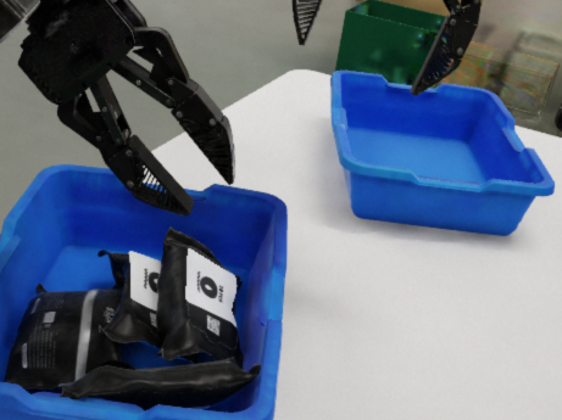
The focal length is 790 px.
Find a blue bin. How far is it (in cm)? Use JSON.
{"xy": [467, 167], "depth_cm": 106.9}
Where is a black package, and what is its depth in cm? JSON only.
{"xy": [211, 289], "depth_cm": 67.0}
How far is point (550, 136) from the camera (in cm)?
121.1
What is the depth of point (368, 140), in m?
1.109
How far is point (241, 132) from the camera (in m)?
1.088
